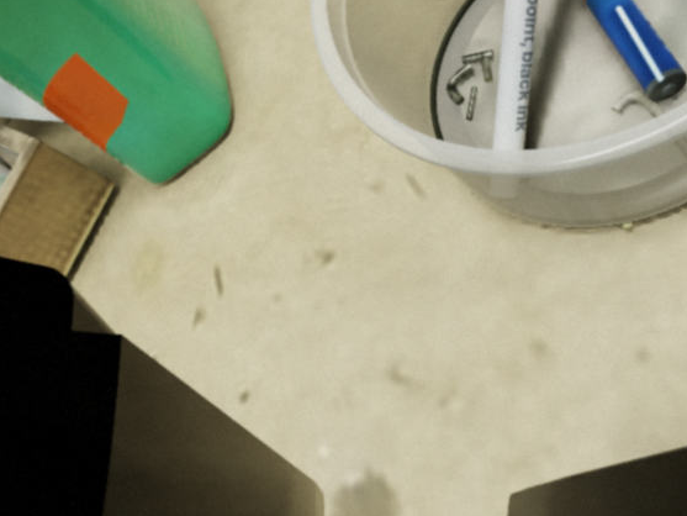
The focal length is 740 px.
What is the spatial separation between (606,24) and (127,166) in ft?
0.536

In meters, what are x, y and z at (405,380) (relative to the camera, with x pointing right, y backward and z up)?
(0.017, -0.204, -0.034)

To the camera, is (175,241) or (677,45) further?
(175,241)

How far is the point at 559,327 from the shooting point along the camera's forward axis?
189 millimetres

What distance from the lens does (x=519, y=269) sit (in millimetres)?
199

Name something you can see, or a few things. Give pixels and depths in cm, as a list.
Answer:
- small metal hardware (450, 90): 22.0 cm

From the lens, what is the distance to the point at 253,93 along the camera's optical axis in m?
0.268

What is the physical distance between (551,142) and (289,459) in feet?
0.379

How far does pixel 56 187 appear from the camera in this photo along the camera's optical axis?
0.263 m

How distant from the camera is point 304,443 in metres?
0.213

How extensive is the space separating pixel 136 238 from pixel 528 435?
158 mm

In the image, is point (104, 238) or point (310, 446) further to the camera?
point (104, 238)

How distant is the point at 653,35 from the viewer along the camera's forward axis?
7.46 inches

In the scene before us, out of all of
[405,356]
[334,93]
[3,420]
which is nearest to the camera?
[3,420]

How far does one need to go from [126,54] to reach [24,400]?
22.3 cm

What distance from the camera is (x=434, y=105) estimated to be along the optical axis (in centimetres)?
22.5

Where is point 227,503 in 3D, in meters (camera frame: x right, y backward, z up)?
(-0.004, -0.029, -0.009)

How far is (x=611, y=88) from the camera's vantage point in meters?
0.200
